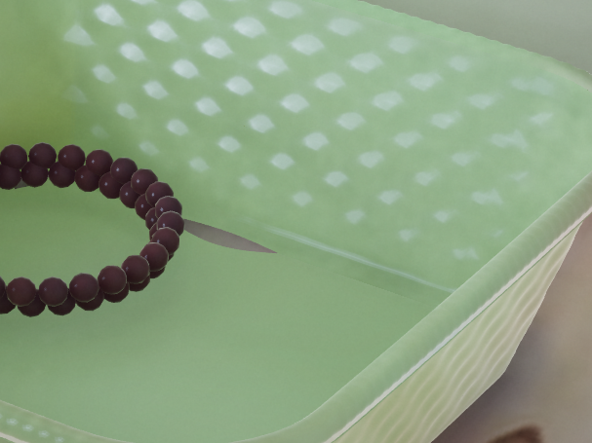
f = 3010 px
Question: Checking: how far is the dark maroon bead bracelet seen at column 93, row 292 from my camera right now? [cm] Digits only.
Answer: 60.1

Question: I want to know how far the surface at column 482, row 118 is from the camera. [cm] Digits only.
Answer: 61.5

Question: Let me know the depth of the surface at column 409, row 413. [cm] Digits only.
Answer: 54.6

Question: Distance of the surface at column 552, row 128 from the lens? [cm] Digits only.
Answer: 60.6

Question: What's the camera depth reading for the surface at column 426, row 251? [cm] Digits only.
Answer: 62.4

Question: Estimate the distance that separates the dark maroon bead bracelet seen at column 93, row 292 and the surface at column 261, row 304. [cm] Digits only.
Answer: 3.8

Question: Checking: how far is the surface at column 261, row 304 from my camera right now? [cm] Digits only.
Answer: 61.9

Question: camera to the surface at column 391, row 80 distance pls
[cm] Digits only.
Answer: 62.4

